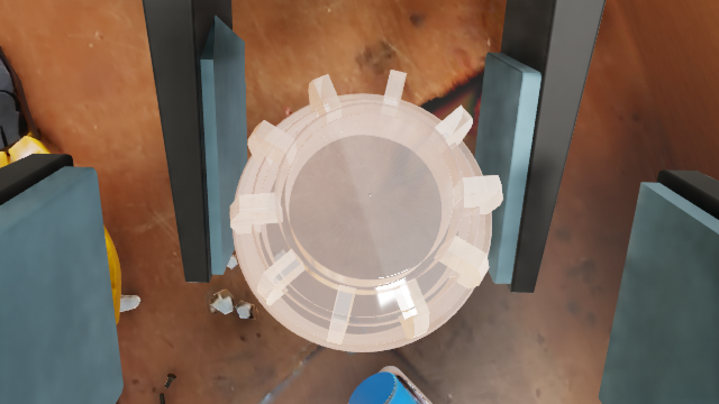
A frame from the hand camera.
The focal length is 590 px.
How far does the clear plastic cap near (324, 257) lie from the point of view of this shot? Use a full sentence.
The distance between the lens and the clear plastic cap near (324, 257) is 0.072 m.
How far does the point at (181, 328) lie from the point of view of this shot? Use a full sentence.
The distance between the lens and the point at (181, 328) is 0.238 m.
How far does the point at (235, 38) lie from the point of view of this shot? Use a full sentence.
The distance between the lens and the point at (235, 38) is 0.112 m.
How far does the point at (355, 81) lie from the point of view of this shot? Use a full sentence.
The distance between the lens and the point at (355, 81) is 0.253 m.
